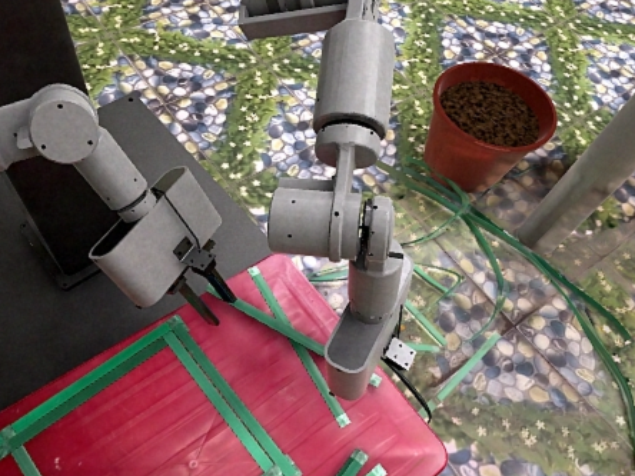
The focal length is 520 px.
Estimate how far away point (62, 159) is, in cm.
47.7
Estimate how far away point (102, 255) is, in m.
0.58
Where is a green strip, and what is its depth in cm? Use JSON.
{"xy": [243, 306], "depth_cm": 75.6}
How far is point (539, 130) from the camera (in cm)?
139.7
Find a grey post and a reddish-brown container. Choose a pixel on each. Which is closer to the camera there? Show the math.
Grey post: pixel (602, 170), depth ≈ 113.7 cm
Reddish-brown container: pixel (445, 155), depth ≈ 142.1 cm
Compare the depths: 113.7 < 142.1
Closer to the camera: grey post
